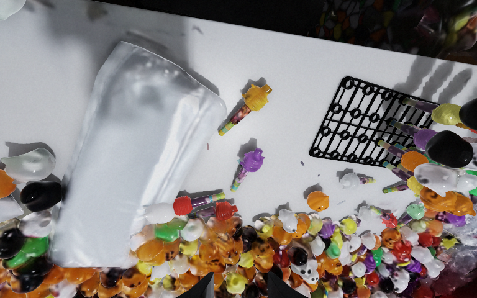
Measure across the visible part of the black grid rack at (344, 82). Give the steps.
True size ≈ 13.1 cm
Edge pixels: (363, 164), (387, 87)
Size in the image = sqrt((387 - 363)^2 + (164 - 87)^2) = 81 px
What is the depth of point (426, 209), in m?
0.460
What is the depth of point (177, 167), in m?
0.284
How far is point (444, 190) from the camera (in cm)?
26.4
